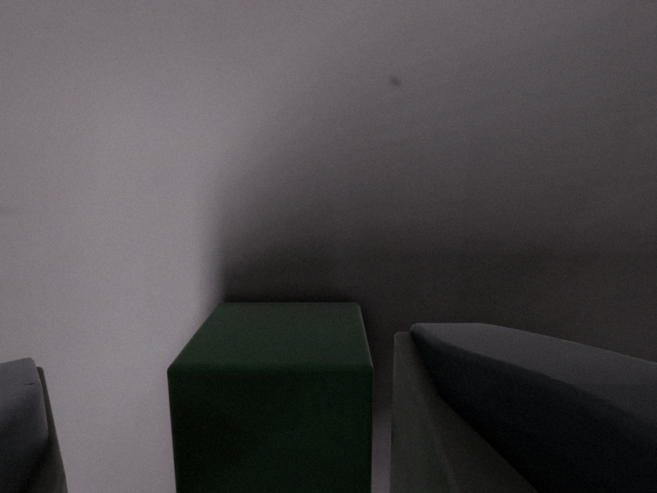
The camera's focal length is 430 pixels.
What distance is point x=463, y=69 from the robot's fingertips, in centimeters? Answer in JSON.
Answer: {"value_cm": 9.9}
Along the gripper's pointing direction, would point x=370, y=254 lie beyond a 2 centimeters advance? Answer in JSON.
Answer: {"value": true}
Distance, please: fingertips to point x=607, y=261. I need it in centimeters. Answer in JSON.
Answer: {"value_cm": 9.4}
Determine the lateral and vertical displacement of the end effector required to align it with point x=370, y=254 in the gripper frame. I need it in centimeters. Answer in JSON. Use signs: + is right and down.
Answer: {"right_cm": 1.3, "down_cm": -3.5}
